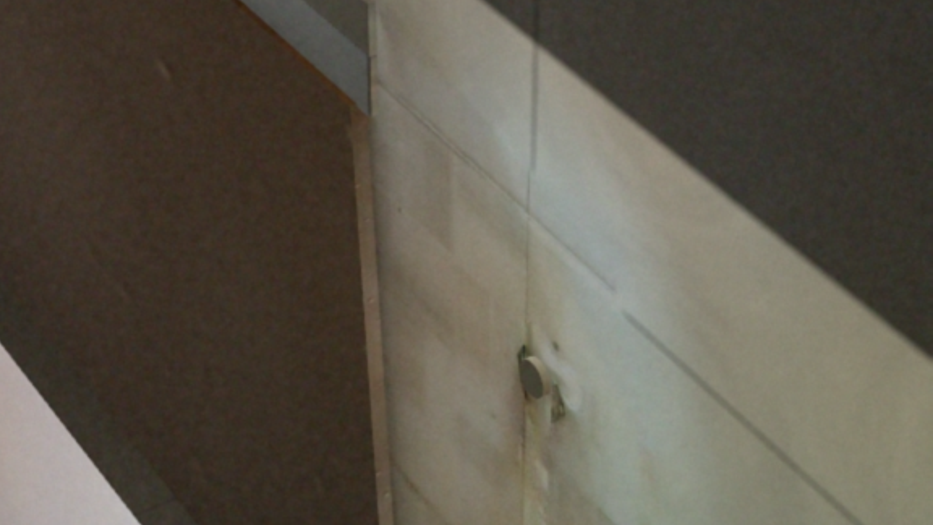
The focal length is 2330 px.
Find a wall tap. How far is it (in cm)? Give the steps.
Position in the image: (533, 367)
Edge pixels: (525, 358), (544, 396)
Apparent size = sqrt((544 - 525)^2 + (396 - 358)^2) = 42 px
Actual size ≈ 2.4 cm
Depth = focal length * actual size / apparent size = 2330 * 2.4 / 42 = 133.1 cm
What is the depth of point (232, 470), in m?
1.813
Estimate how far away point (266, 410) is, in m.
1.704
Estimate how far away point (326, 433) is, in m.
1.615
